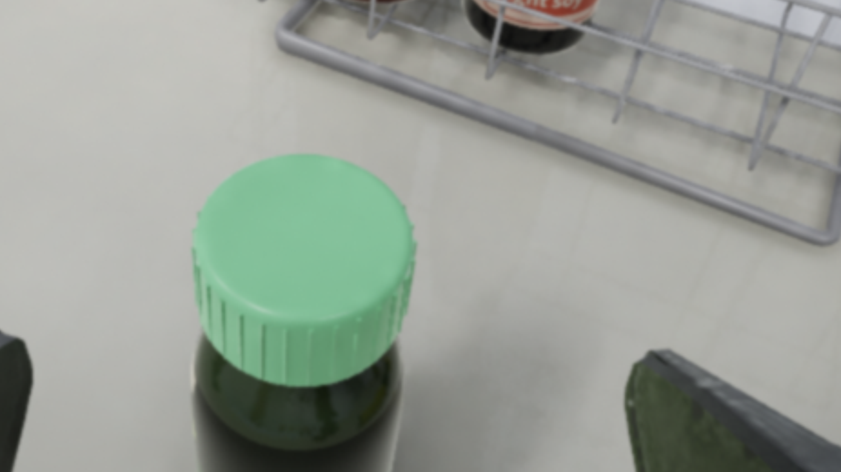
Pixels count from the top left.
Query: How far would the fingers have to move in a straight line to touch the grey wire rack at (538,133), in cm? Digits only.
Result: 22.5
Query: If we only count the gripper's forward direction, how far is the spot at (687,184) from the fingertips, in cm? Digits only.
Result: 15.1
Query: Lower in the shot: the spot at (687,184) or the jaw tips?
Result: the jaw tips
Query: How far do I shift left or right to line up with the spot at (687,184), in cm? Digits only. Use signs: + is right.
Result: 11.8
